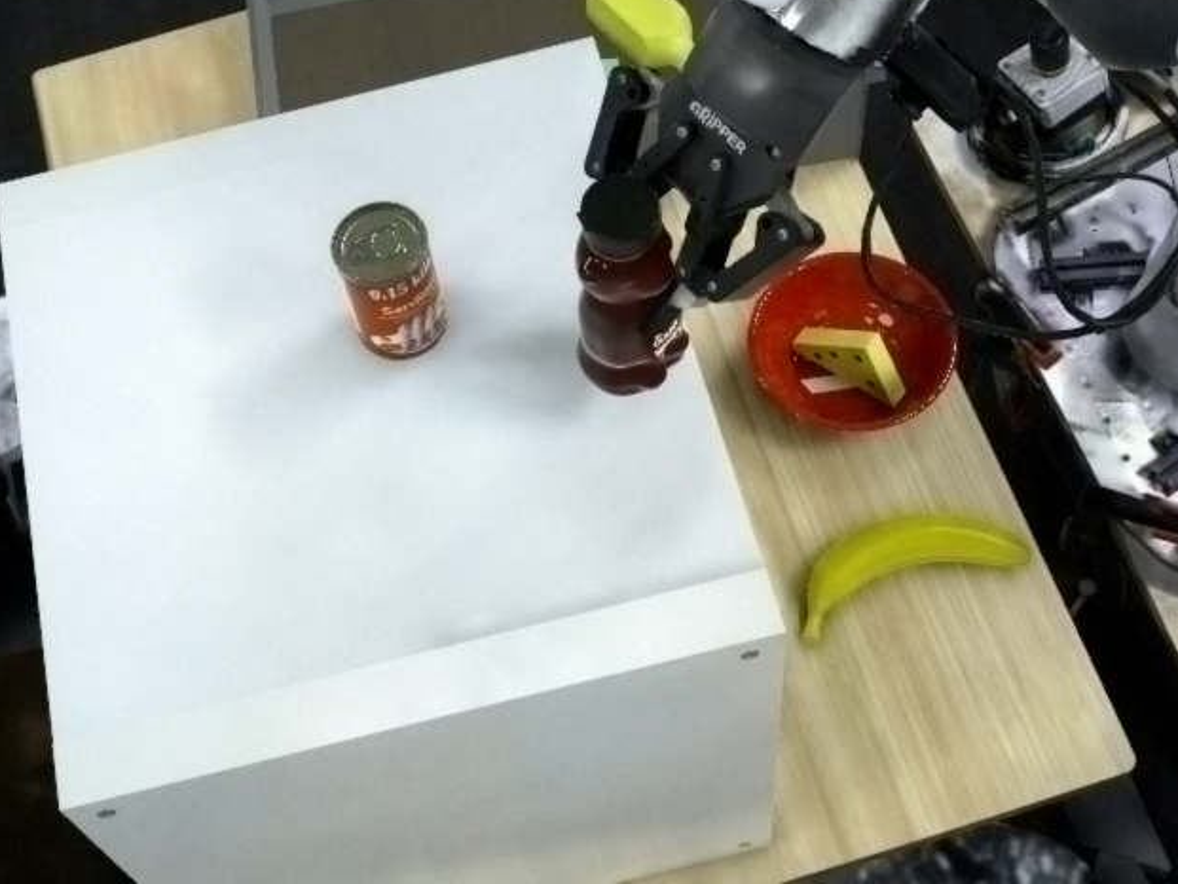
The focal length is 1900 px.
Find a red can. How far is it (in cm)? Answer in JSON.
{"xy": [384, 258], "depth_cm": 103.1}
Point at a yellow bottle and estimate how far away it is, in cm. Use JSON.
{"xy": [632, 2], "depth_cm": 166.9}
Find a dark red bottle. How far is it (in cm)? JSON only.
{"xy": [604, 306], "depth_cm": 95.4}
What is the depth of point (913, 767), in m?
1.353
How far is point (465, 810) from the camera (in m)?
1.128
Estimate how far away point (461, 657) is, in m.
1.000
